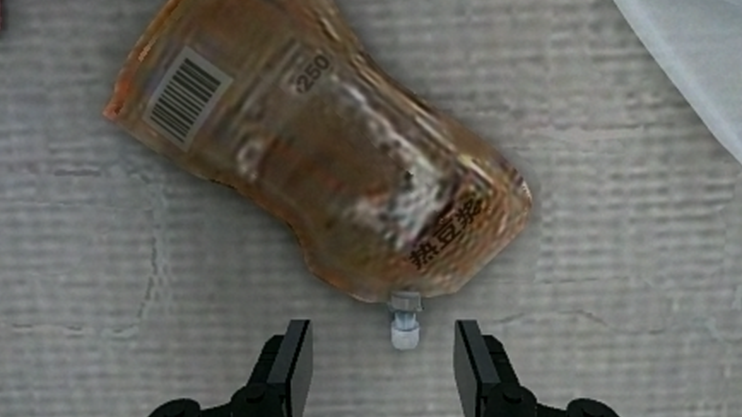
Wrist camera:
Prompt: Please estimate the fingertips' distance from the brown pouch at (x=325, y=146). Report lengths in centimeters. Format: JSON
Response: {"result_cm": 8.4}

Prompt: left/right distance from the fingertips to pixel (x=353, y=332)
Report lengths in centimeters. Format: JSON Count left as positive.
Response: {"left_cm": 1.6}

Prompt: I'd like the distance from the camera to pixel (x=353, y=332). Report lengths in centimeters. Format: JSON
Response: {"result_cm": 26.0}

